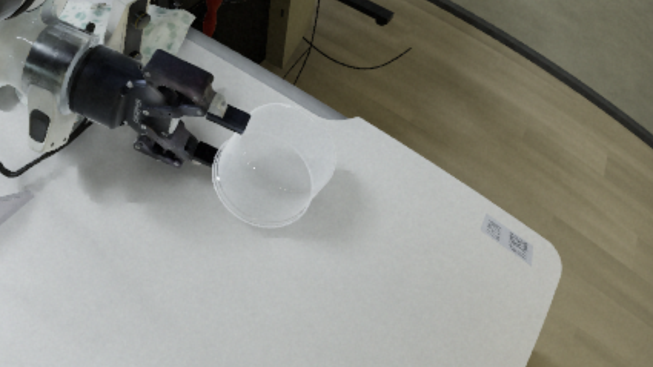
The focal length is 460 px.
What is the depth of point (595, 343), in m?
1.115
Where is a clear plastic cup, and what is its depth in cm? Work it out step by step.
Position in the image: (295, 162)
Endpoints: (233, 213), (316, 118)
Size in the image = √((316 - 233)² + (213 - 118)²) = 126 px
Actual size ≈ 12.5 cm
Depth = focal length · actual size / size in the image = 460 · 12.5 / 126 = 45.6 cm
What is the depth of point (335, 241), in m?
0.479
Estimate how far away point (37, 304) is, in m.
0.410
